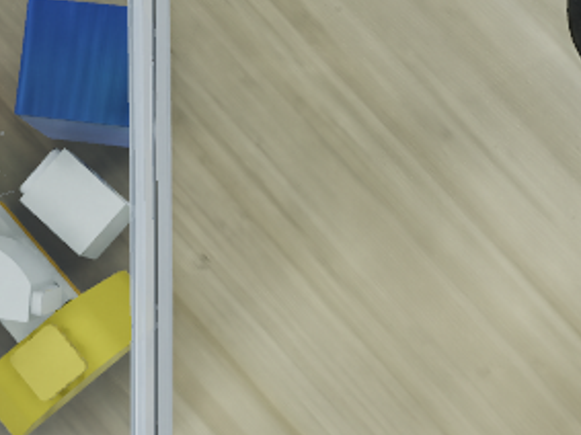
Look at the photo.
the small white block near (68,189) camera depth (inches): 14
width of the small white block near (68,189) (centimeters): 3
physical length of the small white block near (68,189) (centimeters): 5
